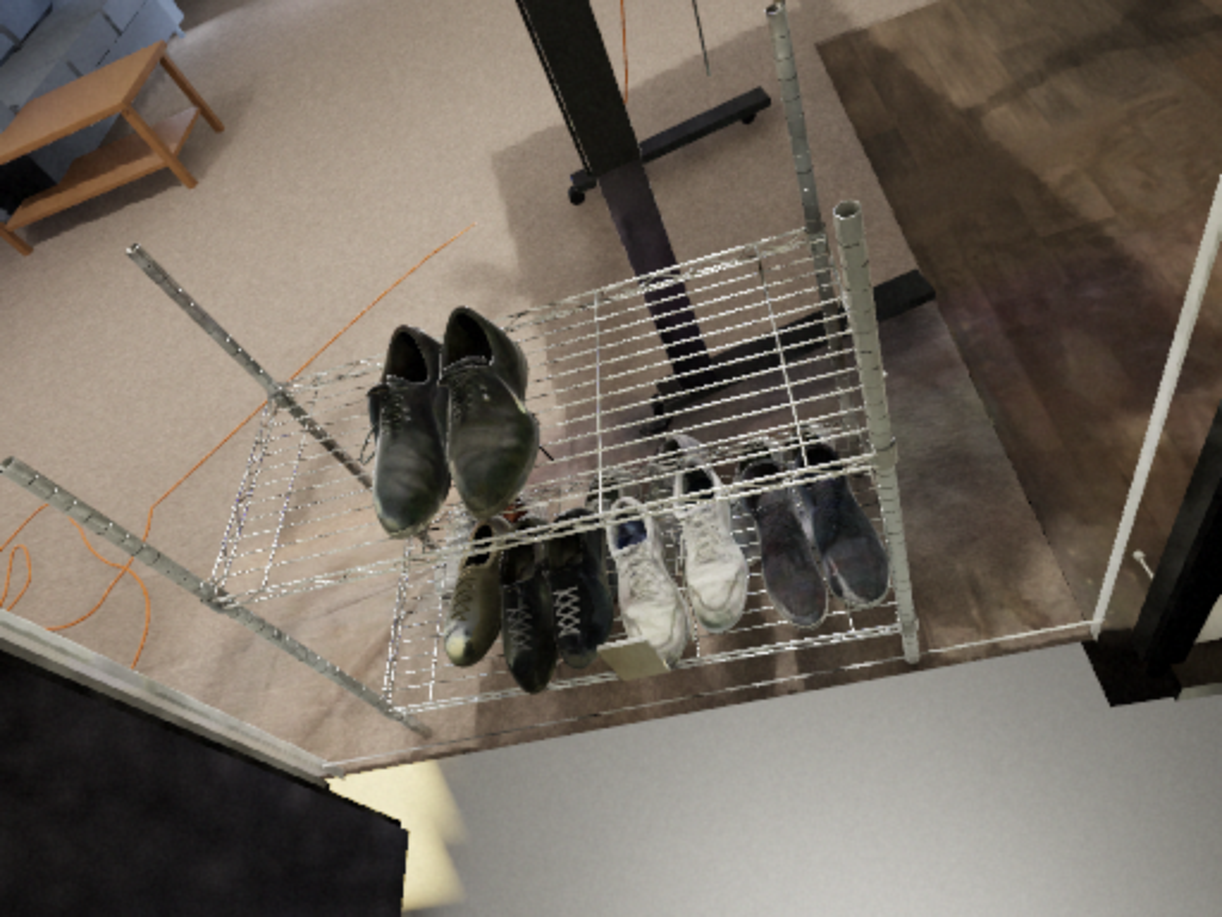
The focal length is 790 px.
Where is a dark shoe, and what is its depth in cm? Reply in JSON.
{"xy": [853, 543], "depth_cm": 119.7}
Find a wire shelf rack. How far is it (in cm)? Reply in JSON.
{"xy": [189, 581], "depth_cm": 103.5}
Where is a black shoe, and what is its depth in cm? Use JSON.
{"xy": [502, 440], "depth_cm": 96.1}
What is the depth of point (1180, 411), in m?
1.37
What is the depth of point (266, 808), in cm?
110.5
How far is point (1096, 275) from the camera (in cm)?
159.5
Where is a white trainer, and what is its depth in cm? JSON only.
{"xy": [707, 540], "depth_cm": 126.5}
